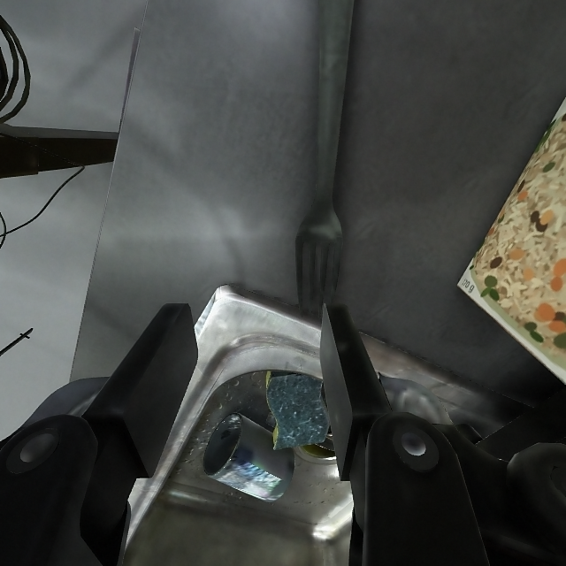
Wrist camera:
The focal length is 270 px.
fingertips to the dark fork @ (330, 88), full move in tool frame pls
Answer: right by 0.026 meters, then up by 0.069 meters, then forward by 0.055 meters
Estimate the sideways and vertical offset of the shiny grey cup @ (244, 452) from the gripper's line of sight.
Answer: left by 0.037 meters, then down by 0.275 meters
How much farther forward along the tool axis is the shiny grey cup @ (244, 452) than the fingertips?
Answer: ~0.125 meters
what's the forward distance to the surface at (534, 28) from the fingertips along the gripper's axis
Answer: ~0.063 meters
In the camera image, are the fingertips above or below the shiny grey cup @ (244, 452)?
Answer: above
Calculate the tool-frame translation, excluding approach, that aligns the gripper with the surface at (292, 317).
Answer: right by 0.014 meters, then down by 0.036 meters
